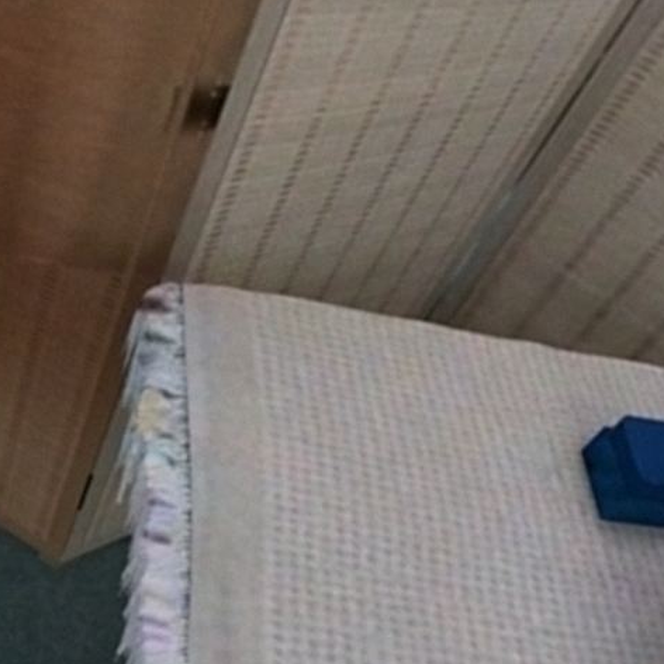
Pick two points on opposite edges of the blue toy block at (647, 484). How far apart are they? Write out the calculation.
Real size ≈ 9.3 cm
Endpoints: (628, 415), (660, 527)
Size in the image = √((660 - 628)² + (527 - 415)²) = 116 px
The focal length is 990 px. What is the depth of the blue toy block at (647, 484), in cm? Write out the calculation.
Depth = focal length × real size / size in the image = 990 × 9.3 / 116 = 79.4 cm
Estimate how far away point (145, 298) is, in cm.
78.4
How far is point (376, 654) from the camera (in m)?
0.64
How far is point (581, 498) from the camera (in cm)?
77.8
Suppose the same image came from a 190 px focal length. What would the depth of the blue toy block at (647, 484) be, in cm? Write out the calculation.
Depth = focal length × real size / size in the image = 190 × 9.3 / 116 = 15.2 cm
